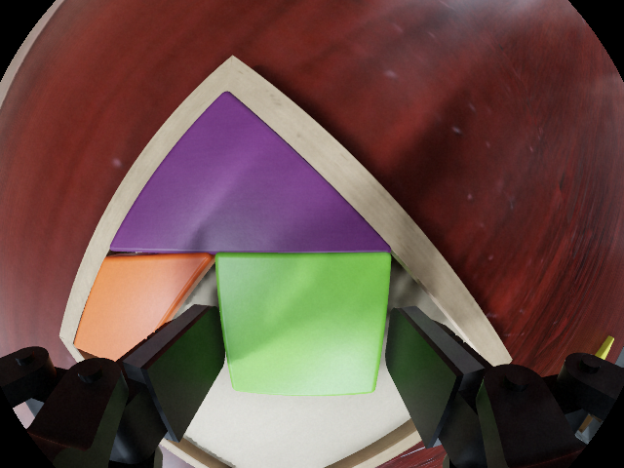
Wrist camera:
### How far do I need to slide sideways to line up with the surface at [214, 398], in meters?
0.038 meters left

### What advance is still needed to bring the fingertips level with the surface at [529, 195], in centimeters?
Roughly 1.4 centimeters

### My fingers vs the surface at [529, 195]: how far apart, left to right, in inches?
3.9 inches right

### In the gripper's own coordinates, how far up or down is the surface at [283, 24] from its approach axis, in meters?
0.114 meters up

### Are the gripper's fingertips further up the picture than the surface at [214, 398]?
Yes

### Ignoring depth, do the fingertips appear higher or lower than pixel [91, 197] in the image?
Lower

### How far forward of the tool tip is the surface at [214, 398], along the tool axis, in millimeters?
Roughly 9 millimeters

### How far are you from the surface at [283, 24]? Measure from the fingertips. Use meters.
Roughly 0.115 meters

